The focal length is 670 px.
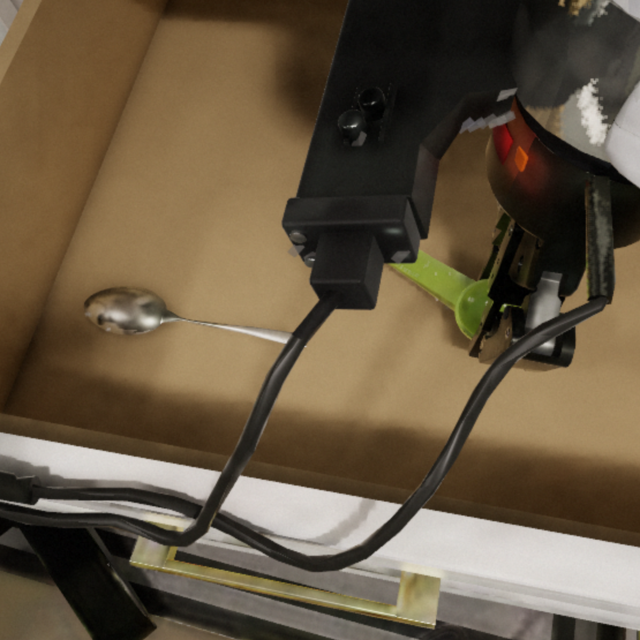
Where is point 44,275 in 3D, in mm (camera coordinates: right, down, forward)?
(-188, -31, 472)

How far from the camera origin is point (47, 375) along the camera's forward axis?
456mm

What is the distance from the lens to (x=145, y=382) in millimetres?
444

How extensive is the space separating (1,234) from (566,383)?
1.176ft

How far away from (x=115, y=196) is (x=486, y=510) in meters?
0.361

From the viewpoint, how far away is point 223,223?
19.08 inches

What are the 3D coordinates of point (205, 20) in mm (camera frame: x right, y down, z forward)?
(-94, -249, 566)

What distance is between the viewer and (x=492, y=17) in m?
0.224

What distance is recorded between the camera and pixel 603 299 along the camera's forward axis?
0.197 m

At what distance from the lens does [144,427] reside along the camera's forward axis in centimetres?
43.2

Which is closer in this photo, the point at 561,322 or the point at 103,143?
the point at 561,322

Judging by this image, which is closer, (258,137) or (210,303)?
(210,303)

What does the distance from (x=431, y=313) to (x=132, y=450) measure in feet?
0.699

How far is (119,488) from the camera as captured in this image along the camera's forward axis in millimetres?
252

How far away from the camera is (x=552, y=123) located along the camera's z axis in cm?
20.4

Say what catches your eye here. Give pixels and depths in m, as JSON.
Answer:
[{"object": "steel spoon", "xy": [143, 316], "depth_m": 0.453}]

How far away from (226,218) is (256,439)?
319mm

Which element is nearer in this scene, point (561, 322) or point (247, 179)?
point (561, 322)
